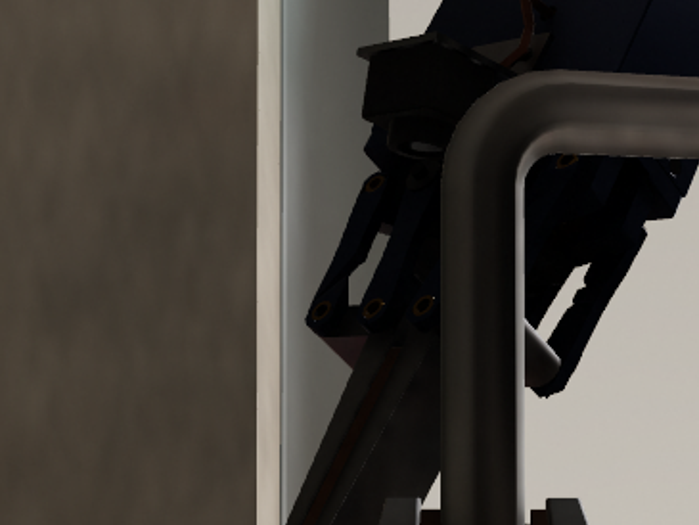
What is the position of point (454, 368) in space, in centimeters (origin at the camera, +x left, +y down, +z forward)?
(-1.3, 1.3, 19.5)

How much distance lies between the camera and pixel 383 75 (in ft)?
1.258

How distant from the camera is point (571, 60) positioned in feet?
1.284

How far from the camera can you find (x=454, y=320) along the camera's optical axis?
0.196 m

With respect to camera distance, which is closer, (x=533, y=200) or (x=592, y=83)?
(x=592, y=83)

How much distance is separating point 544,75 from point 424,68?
174 mm

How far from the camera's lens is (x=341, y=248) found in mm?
409

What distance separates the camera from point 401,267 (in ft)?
1.267

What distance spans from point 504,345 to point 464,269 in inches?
0.42

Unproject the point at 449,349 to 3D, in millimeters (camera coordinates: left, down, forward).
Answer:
(-12, 11, 196)

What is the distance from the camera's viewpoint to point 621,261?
14.97 inches

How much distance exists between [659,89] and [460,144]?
27 mm

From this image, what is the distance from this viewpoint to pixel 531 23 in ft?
1.316

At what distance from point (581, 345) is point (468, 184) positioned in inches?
7.25

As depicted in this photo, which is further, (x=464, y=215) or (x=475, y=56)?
(x=475, y=56)

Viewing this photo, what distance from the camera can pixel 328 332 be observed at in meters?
0.394

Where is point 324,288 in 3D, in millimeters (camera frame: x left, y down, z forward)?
(6, 7, 401)

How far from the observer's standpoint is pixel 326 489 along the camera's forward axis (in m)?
0.357

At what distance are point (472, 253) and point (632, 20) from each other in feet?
0.683
